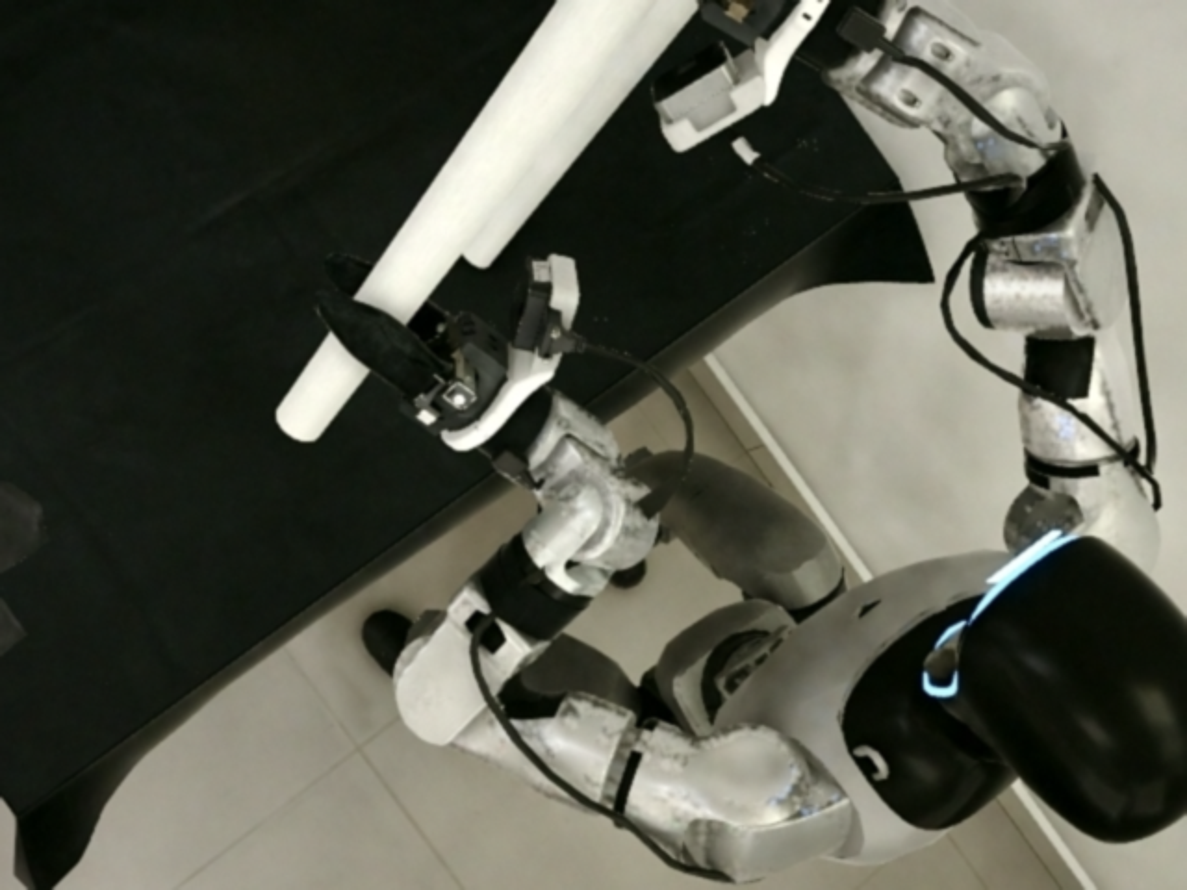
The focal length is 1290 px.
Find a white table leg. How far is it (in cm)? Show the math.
Location: (551, 52)
Edge pixels: (472, 123), (528, 166)
Apparent size = sqrt((528 - 472)^2 + (166 - 123)^2) = 71 px
Real size ≈ 3.5 cm
Depth = focal length * real size / apparent size = 1290 * 3.5 / 71 = 63.6 cm
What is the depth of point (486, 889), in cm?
176.2
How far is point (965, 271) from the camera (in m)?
1.203
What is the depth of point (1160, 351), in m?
1.047
